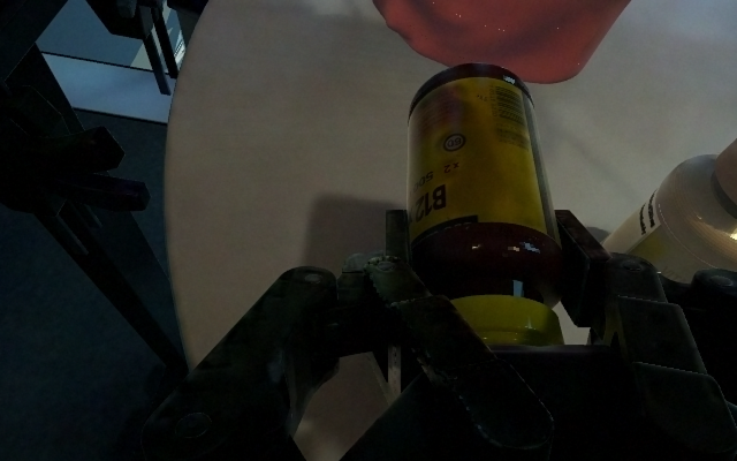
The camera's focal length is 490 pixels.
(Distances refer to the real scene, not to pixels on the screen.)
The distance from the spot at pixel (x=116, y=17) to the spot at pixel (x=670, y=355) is 529 mm.
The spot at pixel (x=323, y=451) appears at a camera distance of 199 mm.
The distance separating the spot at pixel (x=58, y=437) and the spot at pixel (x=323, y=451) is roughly 1219 mm.
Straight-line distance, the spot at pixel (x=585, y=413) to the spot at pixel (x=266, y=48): 303 mm.
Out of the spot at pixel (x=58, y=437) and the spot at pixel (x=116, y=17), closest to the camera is the spot at pixel (x=116, y=17).
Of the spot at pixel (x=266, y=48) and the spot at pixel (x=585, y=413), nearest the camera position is the spot at pixel (x=585, y=413).
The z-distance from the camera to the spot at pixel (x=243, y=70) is 311 mm.
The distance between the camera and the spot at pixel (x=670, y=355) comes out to 85 mm.
